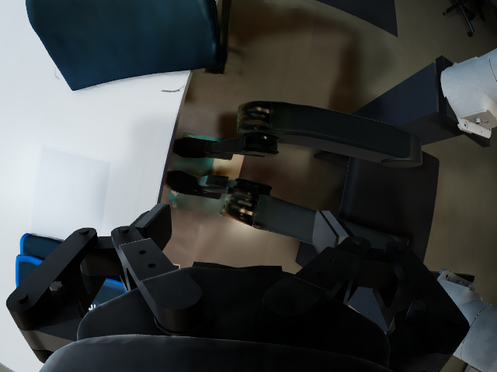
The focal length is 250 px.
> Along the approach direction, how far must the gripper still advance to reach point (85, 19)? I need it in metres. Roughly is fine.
0.11m
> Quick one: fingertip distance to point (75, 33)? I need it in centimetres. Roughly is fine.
31cm
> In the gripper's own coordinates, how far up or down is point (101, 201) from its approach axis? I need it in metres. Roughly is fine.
0.06m down
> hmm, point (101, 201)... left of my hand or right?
left
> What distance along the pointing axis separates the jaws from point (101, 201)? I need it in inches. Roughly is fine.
7in
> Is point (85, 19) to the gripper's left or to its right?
left
